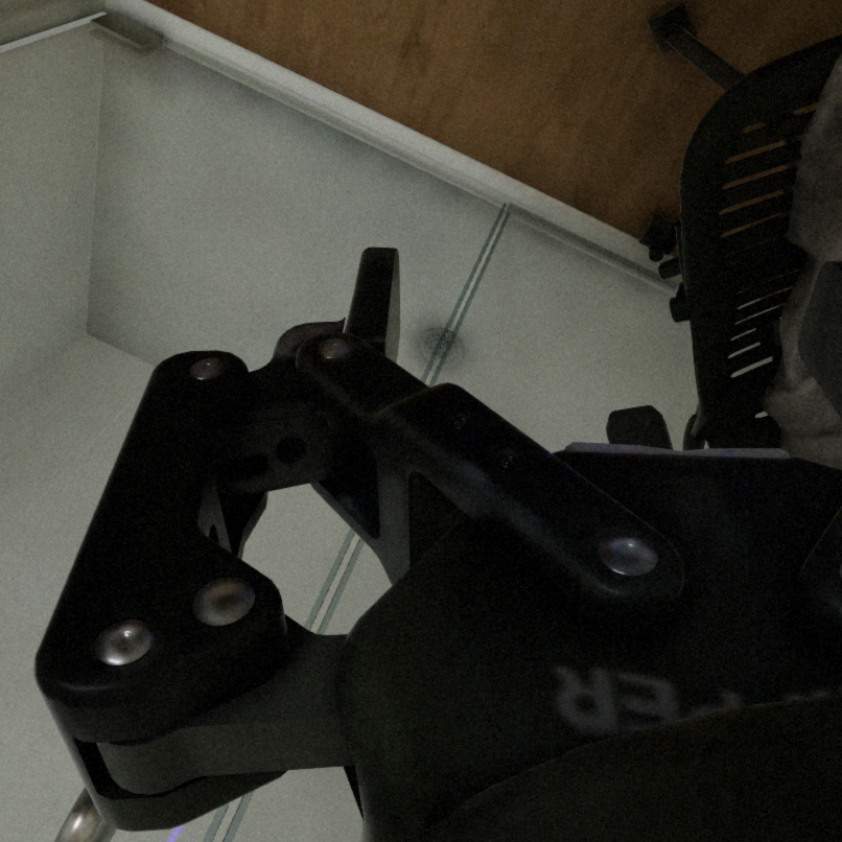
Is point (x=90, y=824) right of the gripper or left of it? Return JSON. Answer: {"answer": "left"}
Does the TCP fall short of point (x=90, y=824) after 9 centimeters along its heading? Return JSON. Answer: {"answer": false}
